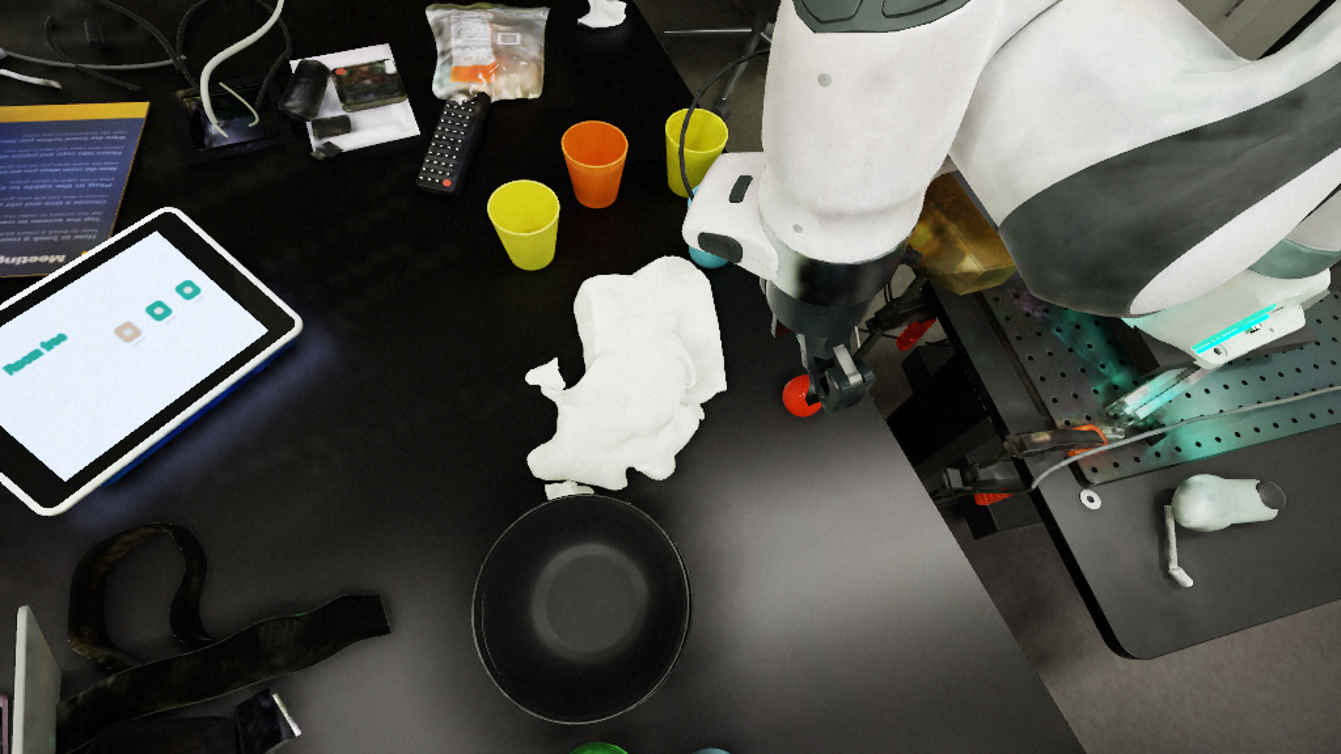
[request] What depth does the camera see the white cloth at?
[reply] Around 648 millimeters.
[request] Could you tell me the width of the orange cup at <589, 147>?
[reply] It measures about 69 millimeters.
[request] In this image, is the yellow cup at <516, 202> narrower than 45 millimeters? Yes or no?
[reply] No.
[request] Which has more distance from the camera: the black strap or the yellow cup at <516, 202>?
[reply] It's the yellow cup.
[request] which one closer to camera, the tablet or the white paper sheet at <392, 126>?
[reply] The tablet, I think.
